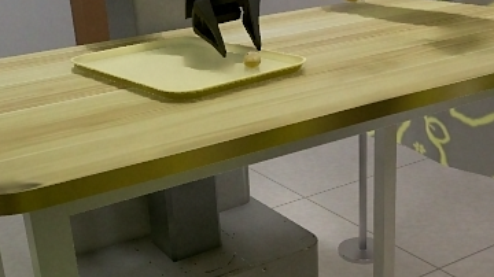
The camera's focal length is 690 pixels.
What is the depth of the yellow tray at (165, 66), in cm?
92.7
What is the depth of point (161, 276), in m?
1.409
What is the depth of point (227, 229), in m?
1.589
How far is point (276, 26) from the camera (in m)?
1.233
